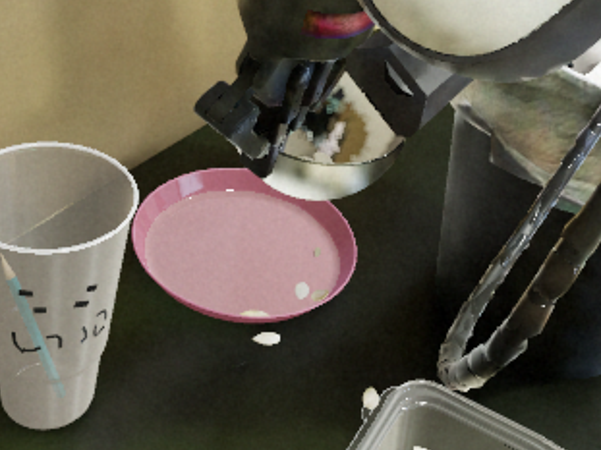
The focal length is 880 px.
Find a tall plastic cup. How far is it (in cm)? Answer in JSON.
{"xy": [4, 201], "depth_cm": 53.0}
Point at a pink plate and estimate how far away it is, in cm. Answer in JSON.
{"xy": [198, 219], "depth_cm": 76.1}
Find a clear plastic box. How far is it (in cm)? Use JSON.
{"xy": [404, 421], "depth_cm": 57.0}
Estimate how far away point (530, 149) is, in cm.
54.4
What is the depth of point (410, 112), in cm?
37.6
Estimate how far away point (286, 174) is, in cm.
55.1
